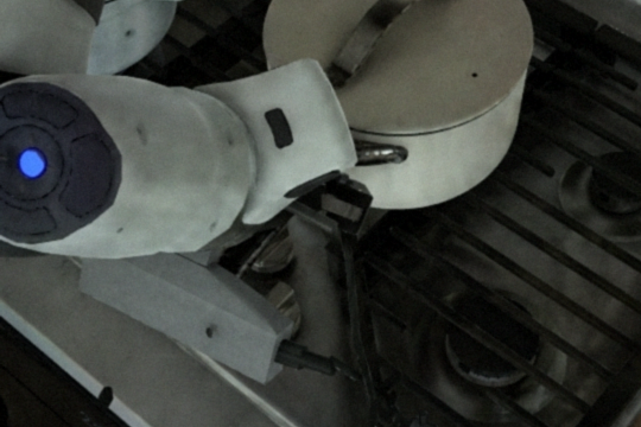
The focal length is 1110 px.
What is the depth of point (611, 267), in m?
0.99
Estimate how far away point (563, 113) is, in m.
1.03
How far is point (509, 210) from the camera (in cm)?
102.8
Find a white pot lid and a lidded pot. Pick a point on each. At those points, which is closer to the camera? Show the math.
White pot lid: pixel (421, 61), depth: about 80.9 cm
Lidded pot: pixel (120, 43), depth: about 98.8 cm
Comparison: 80.9 < 98.8
Answer: white pot lid
